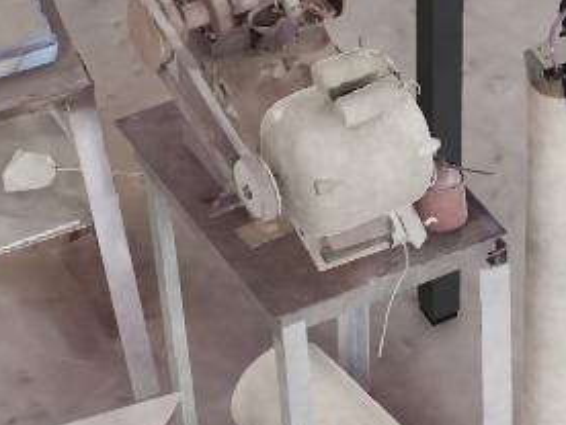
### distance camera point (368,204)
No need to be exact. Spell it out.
Three hundred sixty-one centimetres.

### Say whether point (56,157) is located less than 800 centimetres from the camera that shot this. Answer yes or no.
Yes.

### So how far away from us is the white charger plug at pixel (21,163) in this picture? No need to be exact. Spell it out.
Four hundred fifty-two centimetres.

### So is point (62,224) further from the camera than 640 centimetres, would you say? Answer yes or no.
No.

